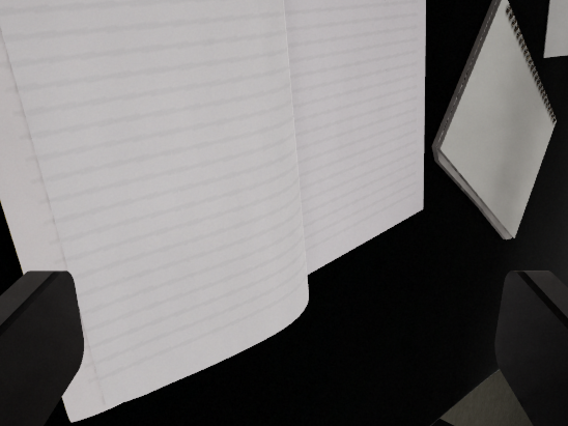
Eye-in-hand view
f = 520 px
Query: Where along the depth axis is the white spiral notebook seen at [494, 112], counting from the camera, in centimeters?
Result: roughly 45.8cm
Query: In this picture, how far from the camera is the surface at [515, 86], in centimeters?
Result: roughly 47.8cm
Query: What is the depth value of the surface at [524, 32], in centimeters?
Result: roughly 49.1cm
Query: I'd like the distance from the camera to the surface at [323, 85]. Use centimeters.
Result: roughly 30.4cm
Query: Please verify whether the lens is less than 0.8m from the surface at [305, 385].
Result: yes
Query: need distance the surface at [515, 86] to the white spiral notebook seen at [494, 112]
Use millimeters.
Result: roughly 44mm
